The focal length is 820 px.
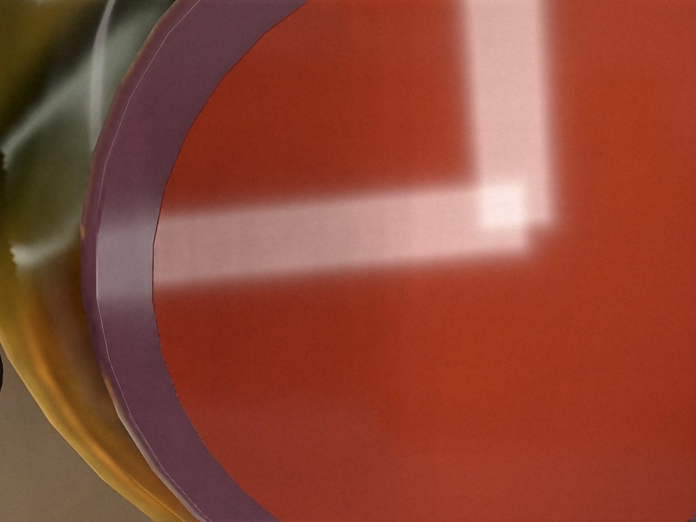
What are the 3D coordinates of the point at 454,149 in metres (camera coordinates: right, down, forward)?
(0.009, -0.009, 0.067)

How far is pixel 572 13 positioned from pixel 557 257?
2.0cm

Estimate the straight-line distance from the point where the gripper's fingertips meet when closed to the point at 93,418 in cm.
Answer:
4.2

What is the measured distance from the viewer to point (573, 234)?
70 mm

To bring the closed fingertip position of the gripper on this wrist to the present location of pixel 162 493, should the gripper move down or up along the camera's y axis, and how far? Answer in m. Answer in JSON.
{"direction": "down", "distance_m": 0.024}

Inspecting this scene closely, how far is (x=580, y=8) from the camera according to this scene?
6.4 cm

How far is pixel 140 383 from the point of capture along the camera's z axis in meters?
0.075

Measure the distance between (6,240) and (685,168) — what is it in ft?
0.230

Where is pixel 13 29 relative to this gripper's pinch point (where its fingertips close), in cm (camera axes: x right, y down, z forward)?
(-4.2, -2.9, 0.0)

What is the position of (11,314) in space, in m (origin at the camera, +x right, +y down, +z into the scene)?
(-0.040, 0.006, 0.097)

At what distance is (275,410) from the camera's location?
0.075 metres

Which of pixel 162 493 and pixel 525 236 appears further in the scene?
pixel 162 493

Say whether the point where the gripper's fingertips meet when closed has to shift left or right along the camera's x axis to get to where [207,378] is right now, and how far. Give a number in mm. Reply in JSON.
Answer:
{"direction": "left", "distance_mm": 20}

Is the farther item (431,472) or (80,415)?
(80,415)

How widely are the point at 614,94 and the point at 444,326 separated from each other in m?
0.024

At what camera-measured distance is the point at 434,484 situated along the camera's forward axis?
7.7cm

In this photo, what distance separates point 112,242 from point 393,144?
0.025m

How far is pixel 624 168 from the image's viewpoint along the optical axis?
6.8 centimetres

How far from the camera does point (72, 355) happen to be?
9.3 cm

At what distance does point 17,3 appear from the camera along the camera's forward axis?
0.085 metres

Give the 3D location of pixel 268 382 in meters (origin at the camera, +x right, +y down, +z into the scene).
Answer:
(-0.007, 0.011, 0.074)

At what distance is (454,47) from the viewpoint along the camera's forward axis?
0.212ft

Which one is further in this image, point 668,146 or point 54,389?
point 54,389

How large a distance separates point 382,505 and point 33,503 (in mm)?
189
